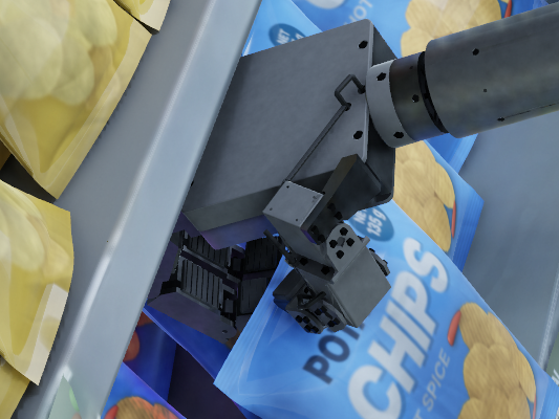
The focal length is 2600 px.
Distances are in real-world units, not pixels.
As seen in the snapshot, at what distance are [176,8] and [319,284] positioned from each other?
6.11 inches

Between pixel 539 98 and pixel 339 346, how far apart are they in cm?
18.9

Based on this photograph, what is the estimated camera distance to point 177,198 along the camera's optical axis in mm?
1209

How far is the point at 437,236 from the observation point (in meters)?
1.616

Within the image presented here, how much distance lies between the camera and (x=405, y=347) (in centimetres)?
137.1

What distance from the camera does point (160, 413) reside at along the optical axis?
1543mm

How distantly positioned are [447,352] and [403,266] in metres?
0.052

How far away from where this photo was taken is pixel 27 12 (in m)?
1.190

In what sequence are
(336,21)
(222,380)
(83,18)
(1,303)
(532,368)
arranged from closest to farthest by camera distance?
(1,303), (83,18), (222,380), (532,368), (336,21)

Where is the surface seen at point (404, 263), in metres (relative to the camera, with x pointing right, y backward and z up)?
(0.067, -1.398, -0.029)

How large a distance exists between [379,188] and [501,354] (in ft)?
0.755

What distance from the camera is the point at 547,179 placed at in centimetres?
169.3

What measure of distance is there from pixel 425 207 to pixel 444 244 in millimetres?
27

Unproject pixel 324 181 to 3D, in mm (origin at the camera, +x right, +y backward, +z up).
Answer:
(22, -1254, 13)

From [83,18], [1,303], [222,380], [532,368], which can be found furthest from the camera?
[532,368]

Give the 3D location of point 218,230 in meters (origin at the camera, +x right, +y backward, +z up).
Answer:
(-0.030, -1.289, -0.011)

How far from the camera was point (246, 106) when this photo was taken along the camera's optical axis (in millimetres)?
1304

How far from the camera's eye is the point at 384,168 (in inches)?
49.70

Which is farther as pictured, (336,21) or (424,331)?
(336,21)

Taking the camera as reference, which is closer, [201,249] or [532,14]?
[532,14]

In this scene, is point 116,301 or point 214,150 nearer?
point 116,301

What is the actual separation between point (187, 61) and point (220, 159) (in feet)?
0.219

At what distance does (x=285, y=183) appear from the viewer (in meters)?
1.246
